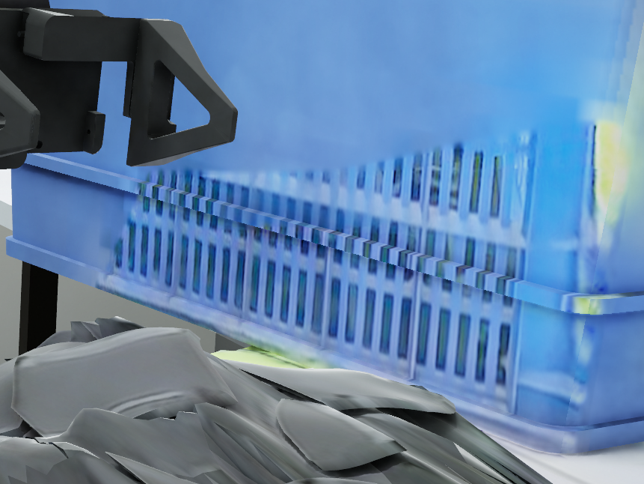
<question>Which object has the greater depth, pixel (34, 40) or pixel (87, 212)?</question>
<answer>pixel (87, 212)</answer>
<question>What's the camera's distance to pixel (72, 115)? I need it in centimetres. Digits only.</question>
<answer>80.3</answer>
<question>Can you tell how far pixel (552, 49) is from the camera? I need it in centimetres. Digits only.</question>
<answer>86.8</answer>
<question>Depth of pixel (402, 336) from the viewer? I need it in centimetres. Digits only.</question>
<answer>96.8</answer>
